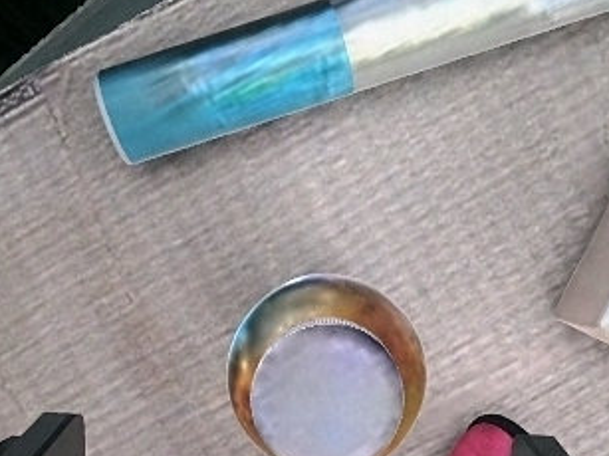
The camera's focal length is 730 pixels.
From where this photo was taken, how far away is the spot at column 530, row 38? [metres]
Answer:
Around 0.364 m.
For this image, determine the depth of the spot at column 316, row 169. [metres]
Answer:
Around 0.361 m.
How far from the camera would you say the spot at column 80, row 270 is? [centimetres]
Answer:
Around 35.8 cm.
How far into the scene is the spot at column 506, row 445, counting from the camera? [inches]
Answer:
Around 12.7 in.
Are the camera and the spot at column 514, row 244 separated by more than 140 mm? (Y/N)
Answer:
Y.
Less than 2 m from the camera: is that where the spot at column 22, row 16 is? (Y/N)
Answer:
Y.
